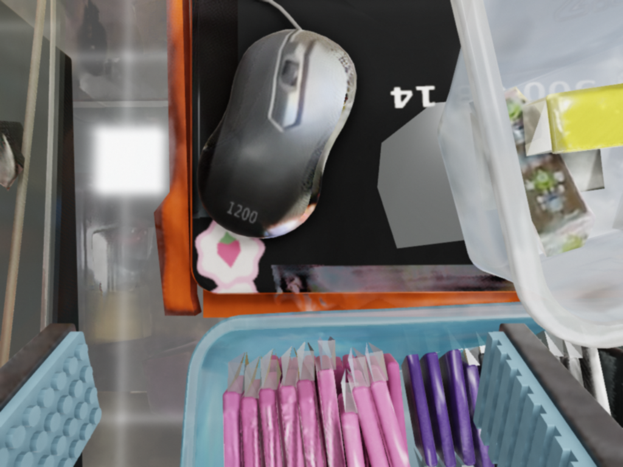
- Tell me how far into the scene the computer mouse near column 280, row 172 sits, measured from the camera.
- 24.5 cm
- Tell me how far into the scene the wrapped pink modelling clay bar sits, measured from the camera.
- 20.5 cm
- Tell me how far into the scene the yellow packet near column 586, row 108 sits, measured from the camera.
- 23.8 cm
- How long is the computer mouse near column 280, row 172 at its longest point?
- 12.2 cm
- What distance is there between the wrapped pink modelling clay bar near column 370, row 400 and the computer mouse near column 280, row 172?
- 12.3 cm
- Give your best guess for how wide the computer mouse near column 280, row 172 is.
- 6.2 cm
